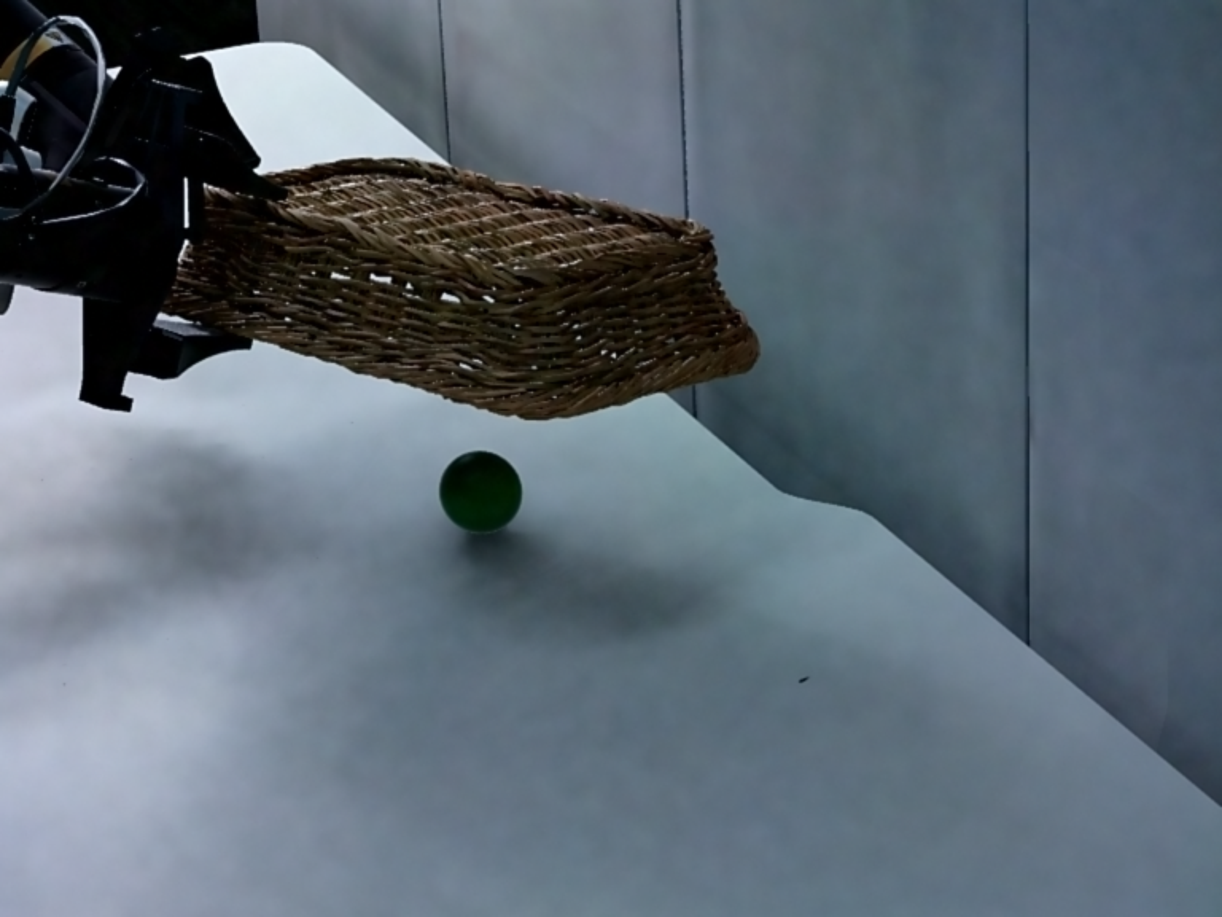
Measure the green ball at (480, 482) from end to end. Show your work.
Actual span ≈ 4.4 cm
Edges: (480, 450), (480, 533)
Apparent span = 533 - 450 = 83 px
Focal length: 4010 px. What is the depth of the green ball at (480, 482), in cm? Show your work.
Depth = focal length × actual span / apparent span = 4010 × 4.4 / 83 = 212.6 cm
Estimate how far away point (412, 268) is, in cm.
197.4
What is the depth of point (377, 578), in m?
2.10
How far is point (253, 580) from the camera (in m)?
2.10
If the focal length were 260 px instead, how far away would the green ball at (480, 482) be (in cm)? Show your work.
Depth = focal length × actual span / apparent span = 260 × 4.4 / 83 = 13.8 cm
